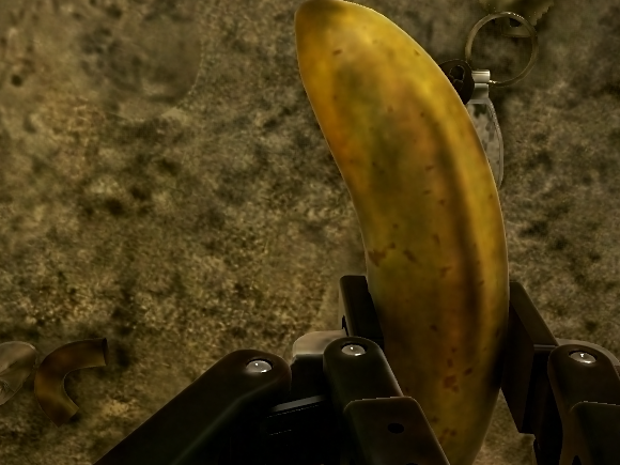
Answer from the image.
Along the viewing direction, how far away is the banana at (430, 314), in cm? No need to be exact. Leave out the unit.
14
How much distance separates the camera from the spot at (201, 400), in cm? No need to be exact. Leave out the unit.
11
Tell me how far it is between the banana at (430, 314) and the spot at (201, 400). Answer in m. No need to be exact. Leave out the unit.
0.06
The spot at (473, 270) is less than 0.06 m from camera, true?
No
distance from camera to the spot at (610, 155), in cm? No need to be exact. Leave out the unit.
24
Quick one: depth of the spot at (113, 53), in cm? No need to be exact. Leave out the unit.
23
